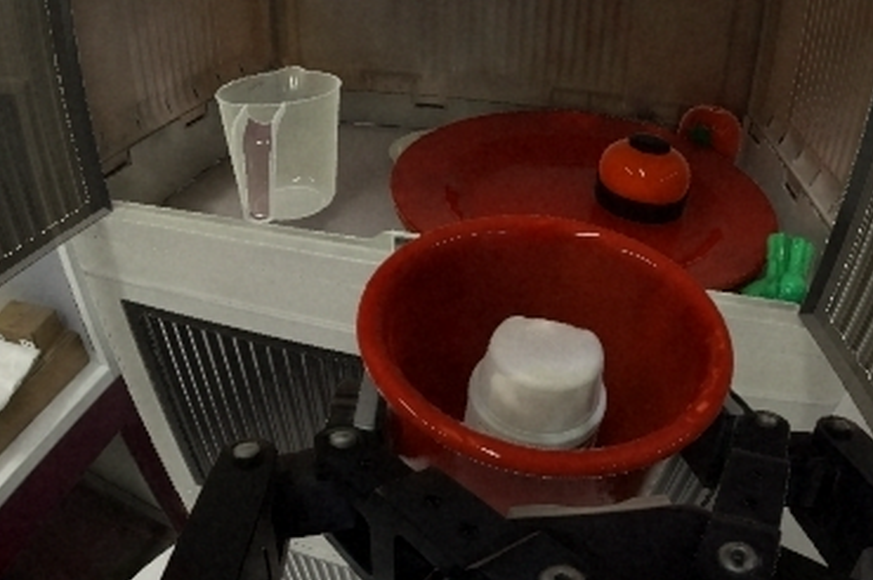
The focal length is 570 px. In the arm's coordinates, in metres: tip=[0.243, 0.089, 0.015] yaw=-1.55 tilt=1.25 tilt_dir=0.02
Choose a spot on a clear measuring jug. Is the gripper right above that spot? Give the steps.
Clear measuring jug: pixel (300, 123)
Going straight down, the gripper lands at: (508, 461)
Gap right in the image ≈ -0.100 m
Gap up in the image ≈ 0.203 m
Image right, in the arm's axes = (cos(yaw), sin(yaw)) = (cos(-1.55), sin(-1.55)) = (0.021, -1.000)
Image up, in the arm's axes = (-sin(yaw), cos(yaw)) = (1.000, 0.021)
Move = gap right × image right + gap up × image up = -0.100 × (0.021, -1.000) + 0.203 × (1.000, 0.021) = (0.201, 0.104) m
New position = tip + move = (0.243, 0.089) + (0.201, 0.104) = (0.444, 0.193) m
Distance to move = √(0.201² + 0.104²) = 0.226 m
Lined up (within 0.02 m)? 0.226 ≥ 0.02, so no
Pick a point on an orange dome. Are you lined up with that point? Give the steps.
Orange dome: pixel (659, 194)
Going straight down, the gripper lands at: (508, 461)
Gap right in the image ≈ 0.122 m
Gap up in the image ≈ 0.183 m
Image right, in the arm's axes = (cos(yaw), sin(yaw)) = (cos(-1.55), sin(-1.55)) = (0.021, -1.000)
Image up, in the arm's axes = (-sin(yaw), cos(yaw)) = (1.000, 0.021)
Move = gap right × image right + gap up × image up = 0.122 × (0.021, -1.000) + 0.183 × (1.000, 0.021) = (0.186, -0.118) m
New position = tip + move = (0.243, 0.089) + (0.186, -0.118) = (0.429, -0.029) m
Distance to move = √(0.186² + (-0.118)²) = 0.220 m
Lined up (within 0.02 m)? 0.220 ≥ 0.02, so no
